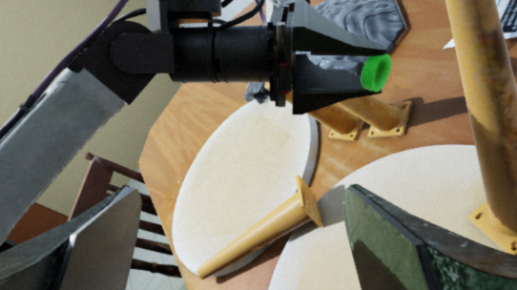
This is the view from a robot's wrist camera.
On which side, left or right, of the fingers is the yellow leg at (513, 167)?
Right.

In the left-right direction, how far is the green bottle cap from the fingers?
114 mm right.

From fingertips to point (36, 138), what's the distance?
~244 mm.

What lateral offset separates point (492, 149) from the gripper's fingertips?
204 mm right.

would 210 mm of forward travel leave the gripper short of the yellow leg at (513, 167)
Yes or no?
No.

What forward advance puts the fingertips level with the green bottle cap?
~160 mm.

